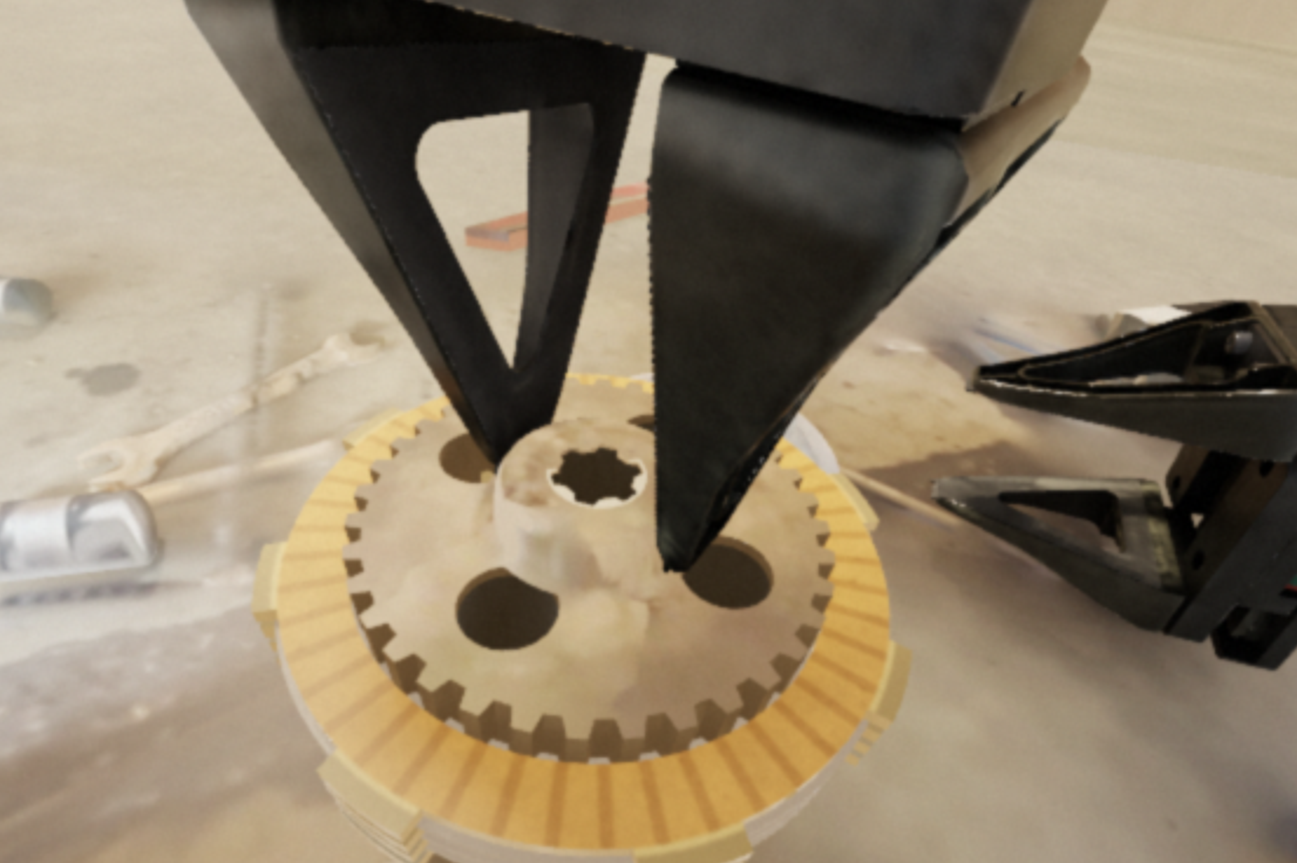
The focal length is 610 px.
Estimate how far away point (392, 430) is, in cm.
13.9
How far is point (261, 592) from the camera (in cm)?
10.5
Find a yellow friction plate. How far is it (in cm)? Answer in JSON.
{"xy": [444, 775], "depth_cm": 8.6}
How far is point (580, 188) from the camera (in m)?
0.099
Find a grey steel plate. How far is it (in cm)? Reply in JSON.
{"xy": [425, 821], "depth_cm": 8.4}
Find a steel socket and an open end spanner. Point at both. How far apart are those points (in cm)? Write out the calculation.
Steel socket: at (36, 533), depth ≈ 18.5 cm
Open end spanner: at (144, 451), depth ≈ 23.9 cm
Difference in the image plane ≈ 3.1 cm
Depth difference = 23.9 − 18.5 = 5.4 cm
Distance = √(difference in the image plane² + depth difference²) = √(3.1² + 5.4²) = 6.2 cm
